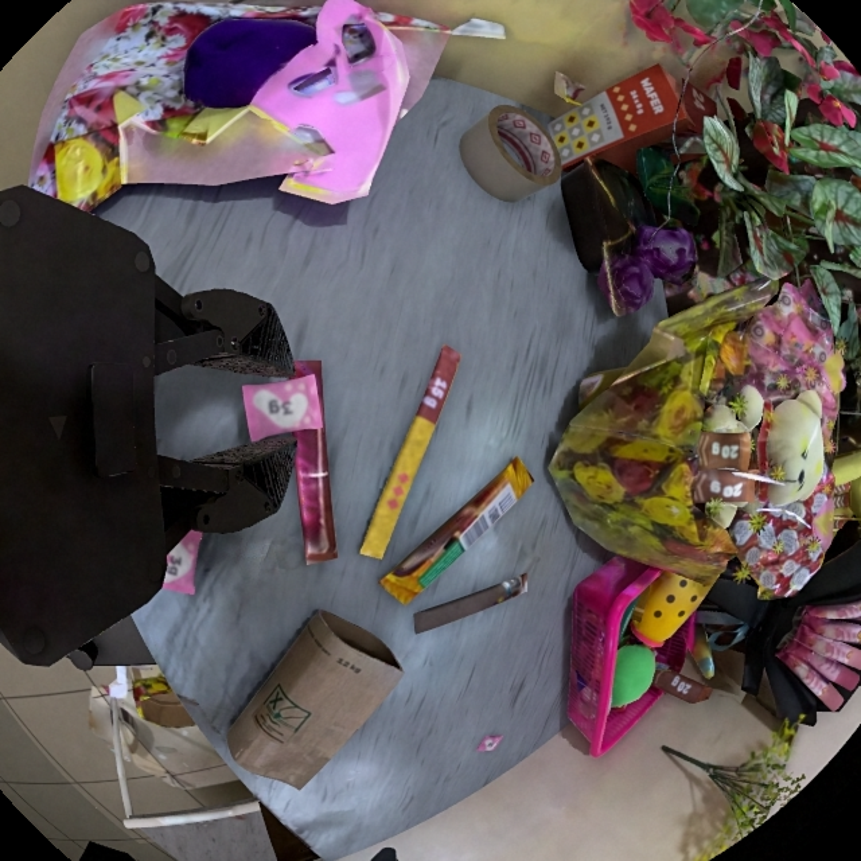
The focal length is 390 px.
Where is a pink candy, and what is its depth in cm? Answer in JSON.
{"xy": [292, 400], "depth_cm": 18.9}
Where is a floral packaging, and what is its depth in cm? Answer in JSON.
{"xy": [125, 136], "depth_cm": 14.0}
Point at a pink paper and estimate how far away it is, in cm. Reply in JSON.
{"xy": [367, 109], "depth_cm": 19.9}
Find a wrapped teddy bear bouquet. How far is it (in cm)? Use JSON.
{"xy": [762, 493], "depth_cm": 22.7}
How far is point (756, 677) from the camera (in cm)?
33.0
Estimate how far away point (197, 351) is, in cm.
10.2
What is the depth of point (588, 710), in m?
0.38
